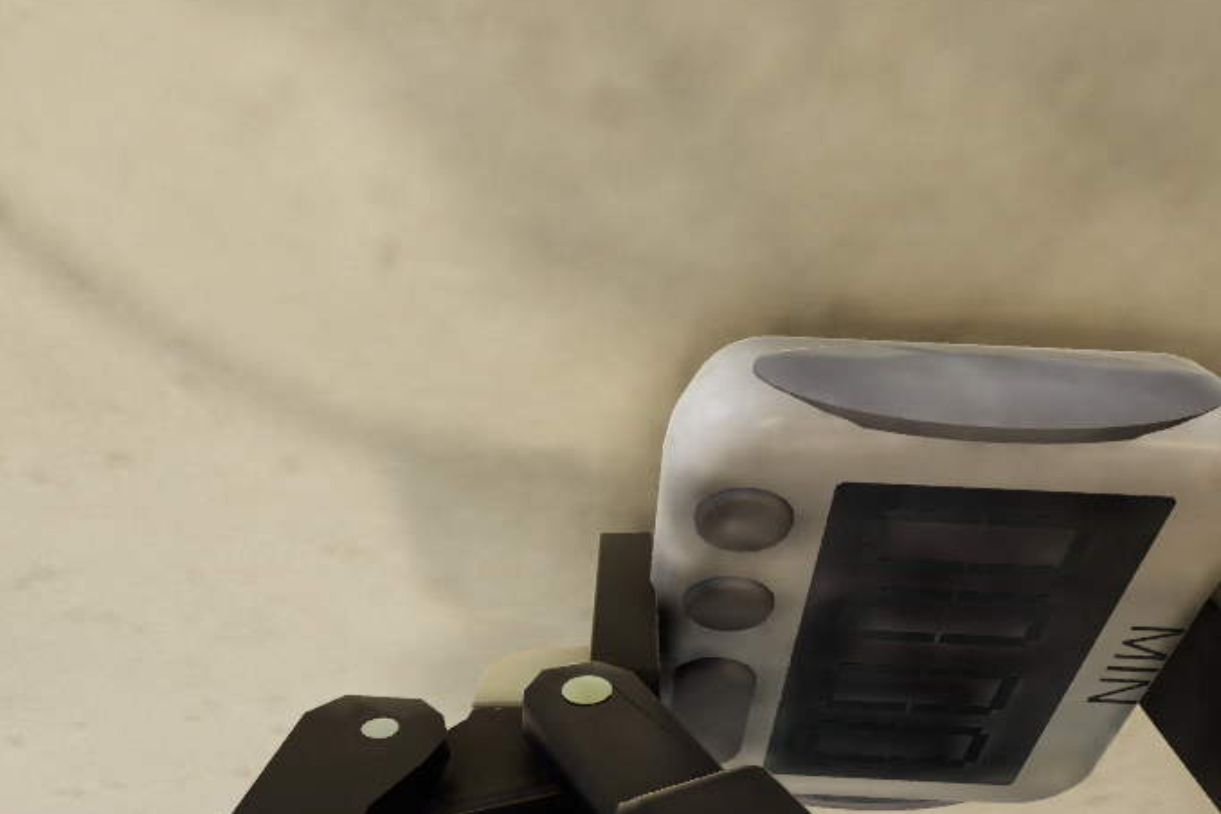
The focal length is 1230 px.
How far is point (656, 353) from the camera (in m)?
0.143
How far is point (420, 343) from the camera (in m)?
0.143
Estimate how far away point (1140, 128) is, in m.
0.121
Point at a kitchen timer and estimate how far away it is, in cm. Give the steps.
Location: (809, 622)
Opposite edges: (652, 565), (1213, 590)
Apparent size = √((1213 - 652)² + (590 - 565)²) = 562 px
Physical size ≈ 6.1 cm
Depth = focal length · physical size / apparent size = 1230 · 6.1 / 562 = 13.4 cm
